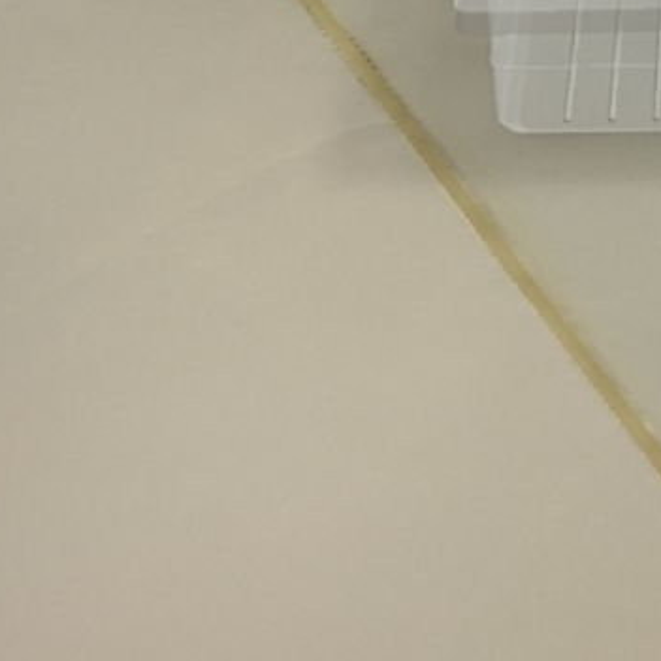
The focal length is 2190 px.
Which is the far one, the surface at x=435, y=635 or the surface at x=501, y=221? The surface at x=501, y=221
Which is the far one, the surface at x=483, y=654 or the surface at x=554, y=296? The surface at x=554, y=296
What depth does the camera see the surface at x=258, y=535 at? 43cm
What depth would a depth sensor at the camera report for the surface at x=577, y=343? 46cm
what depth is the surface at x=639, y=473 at 43cm
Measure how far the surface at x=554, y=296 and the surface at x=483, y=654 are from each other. 9cm
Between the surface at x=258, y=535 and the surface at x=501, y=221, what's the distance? 10cm
